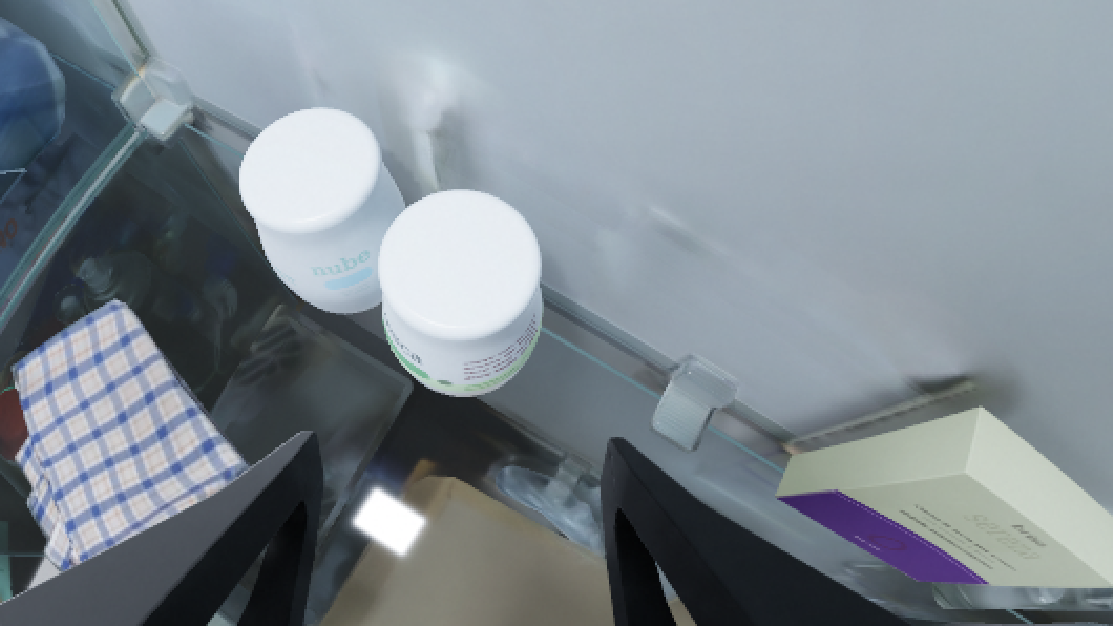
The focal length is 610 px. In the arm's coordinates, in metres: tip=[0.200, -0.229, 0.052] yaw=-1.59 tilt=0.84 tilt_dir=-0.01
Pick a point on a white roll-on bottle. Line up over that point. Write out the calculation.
White roll-on bottle: pixel (460, 248)
Where the gripper would land: (468, 489)
Offset right in the picture ≈ -0.002 m
Offset up in the picture ≈ 0.060 m
Picture right, in the arm's axes = (cos(yaw), sin(yaw)) = (cos(-1.59), sin(-1.59)) = (-0.019, -1.000)
Picture up, in the arm's axes = (-sin(yaw), cos(yaw)) = (1.000, -0.019)
Move = offset right × picture right + offset up × picture up = -0.002 × (-0.019, -1.000) + 0.060 × (1.000, -0.019) = (0.060, 0.001) m
New position = tip + move = (0.200, -0.229) + (0.060, 0.001) = (0.260, -0.228) m
Length of the move = √(0.060² + 0.001²) = 0.060 m
Already lined up (within 0.02 m)? 0.060 ≥ 0.02, so no
